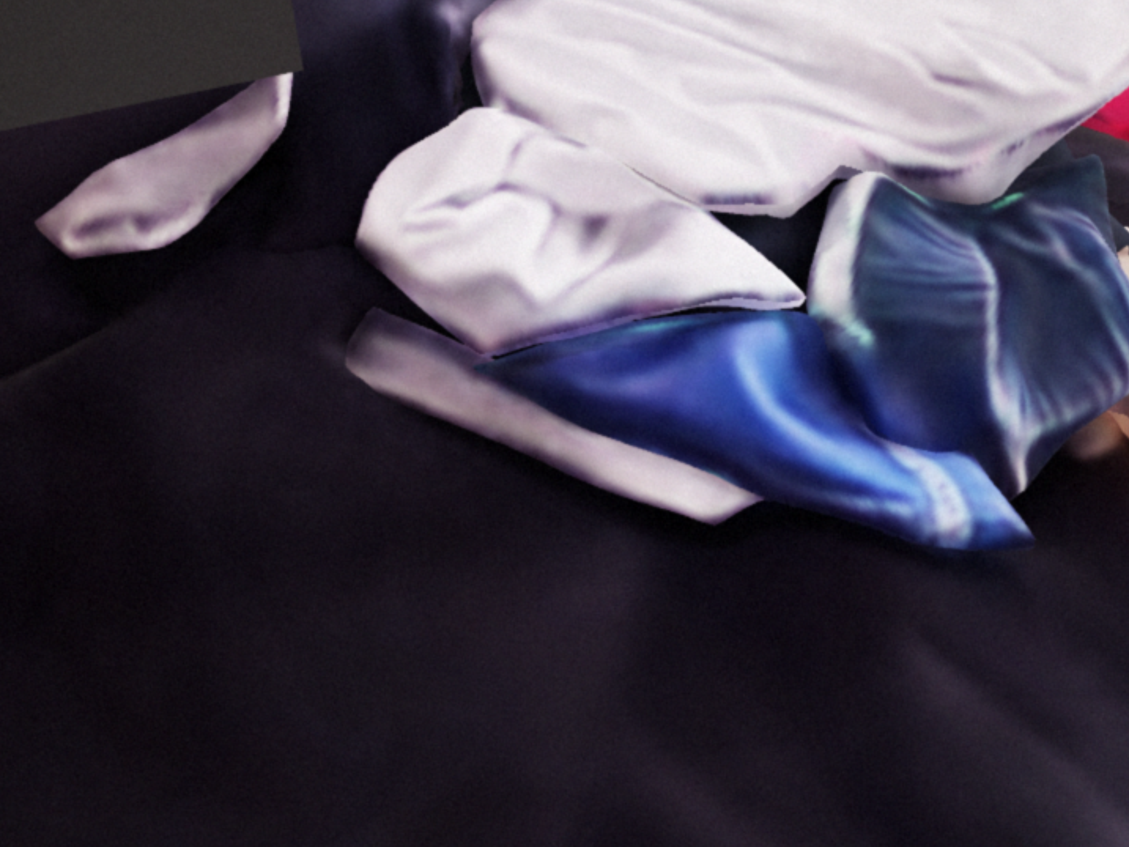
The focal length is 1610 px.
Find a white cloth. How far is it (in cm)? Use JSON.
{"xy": [506, 218], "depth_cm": 32.1}
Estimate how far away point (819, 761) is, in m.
0.32
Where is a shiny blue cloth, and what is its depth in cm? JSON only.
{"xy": [693, 388], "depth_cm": 32.7}
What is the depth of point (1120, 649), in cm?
37.2
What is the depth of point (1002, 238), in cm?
39.1
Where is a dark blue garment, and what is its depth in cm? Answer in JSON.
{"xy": [945, 347], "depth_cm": 35.4}
